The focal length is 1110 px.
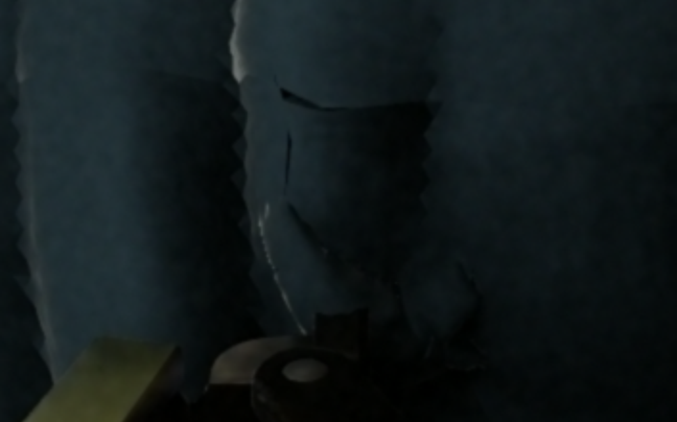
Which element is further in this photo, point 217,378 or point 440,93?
point 440,93

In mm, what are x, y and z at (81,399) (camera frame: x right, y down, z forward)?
(-25, 19, 110)

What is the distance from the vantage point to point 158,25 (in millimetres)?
153

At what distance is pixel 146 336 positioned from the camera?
5.88 inches

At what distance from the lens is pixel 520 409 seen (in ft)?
0.514

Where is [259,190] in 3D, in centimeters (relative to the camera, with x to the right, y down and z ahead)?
(-1.1, -0.3, 15.7)

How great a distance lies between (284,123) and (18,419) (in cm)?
6.0

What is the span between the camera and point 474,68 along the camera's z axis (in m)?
0.149

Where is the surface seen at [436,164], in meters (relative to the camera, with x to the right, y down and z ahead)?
(0.014, -0.007, 0.154)

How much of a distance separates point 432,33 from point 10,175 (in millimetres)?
68

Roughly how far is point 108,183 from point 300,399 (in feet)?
0.163

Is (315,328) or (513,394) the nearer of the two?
(315,328)

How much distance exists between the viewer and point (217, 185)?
161mm

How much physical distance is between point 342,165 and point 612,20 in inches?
1.53

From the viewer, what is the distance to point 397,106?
0.488ft

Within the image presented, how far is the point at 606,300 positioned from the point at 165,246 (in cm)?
5.9

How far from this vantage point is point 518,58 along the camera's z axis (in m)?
0.145

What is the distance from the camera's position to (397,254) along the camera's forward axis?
155mm

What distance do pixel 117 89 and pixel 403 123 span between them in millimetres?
39

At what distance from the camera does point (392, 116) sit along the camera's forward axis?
0.484ft
